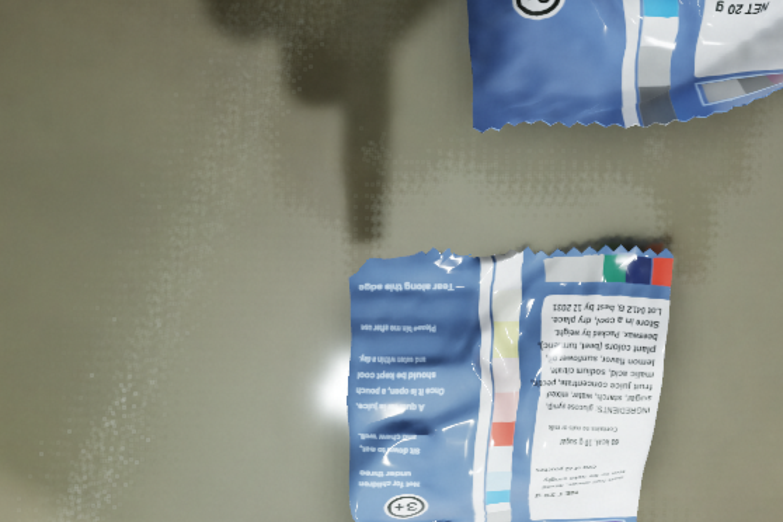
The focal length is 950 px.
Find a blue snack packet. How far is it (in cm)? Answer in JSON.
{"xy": [556, 402], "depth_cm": 20.1}
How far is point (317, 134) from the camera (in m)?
0.18
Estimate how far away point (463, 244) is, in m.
0.19
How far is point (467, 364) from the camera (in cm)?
19.7
